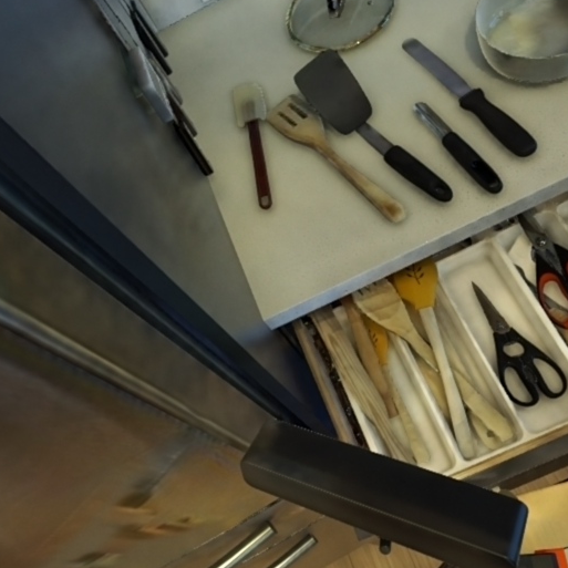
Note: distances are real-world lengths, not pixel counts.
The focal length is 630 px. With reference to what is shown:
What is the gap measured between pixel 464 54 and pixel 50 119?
2.392 feet

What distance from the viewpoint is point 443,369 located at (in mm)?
873

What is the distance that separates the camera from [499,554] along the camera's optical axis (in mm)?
352

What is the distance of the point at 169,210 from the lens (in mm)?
601

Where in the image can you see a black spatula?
(328,82)

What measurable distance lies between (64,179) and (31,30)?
0.14 m

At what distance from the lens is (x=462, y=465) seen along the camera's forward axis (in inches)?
32.28

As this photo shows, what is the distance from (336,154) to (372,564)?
1.06 meters

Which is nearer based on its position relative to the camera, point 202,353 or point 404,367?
point 202,353

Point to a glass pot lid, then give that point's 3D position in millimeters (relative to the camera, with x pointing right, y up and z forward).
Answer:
[317, 19], at (54, 430, 1022)

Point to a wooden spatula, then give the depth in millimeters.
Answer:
(359, 384), 904 millimeters

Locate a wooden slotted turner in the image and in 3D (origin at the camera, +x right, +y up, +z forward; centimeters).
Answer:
(313,135), at (4.4, 22.2, 94.4)

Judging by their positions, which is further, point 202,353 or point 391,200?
point 391,200

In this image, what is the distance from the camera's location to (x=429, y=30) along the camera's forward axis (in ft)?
3.21

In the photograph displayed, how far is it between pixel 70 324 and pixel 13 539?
24.6cm

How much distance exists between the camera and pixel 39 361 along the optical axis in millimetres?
324

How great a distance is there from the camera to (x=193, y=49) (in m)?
1.11

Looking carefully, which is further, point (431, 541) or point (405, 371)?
point (405, 371)

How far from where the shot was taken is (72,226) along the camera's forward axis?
0.42 meters

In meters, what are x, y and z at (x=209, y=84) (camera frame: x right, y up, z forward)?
(-0.126, 0.338, 1.062)

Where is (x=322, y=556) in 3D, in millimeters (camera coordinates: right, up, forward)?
(80, -570, 1346)
